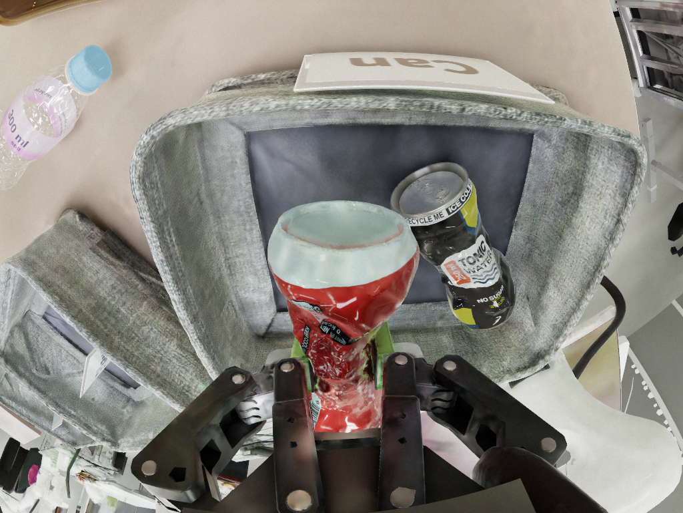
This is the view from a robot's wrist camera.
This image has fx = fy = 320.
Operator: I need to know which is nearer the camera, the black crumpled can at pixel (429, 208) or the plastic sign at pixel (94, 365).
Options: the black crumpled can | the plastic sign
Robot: the black crumpled can
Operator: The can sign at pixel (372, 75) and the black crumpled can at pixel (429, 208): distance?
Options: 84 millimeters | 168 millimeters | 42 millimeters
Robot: 84 millimeters
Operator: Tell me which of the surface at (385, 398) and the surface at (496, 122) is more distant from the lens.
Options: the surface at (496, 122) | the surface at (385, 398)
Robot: the surface at (496, 122)
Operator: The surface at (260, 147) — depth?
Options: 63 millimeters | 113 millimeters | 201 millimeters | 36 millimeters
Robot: 201 millimeters
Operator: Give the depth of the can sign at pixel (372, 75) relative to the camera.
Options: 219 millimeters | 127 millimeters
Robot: 127 millimeters
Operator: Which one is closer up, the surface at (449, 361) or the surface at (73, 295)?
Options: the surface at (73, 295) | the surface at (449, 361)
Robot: the surface at (449, 361)
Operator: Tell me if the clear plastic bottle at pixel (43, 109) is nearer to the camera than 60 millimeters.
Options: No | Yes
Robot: No
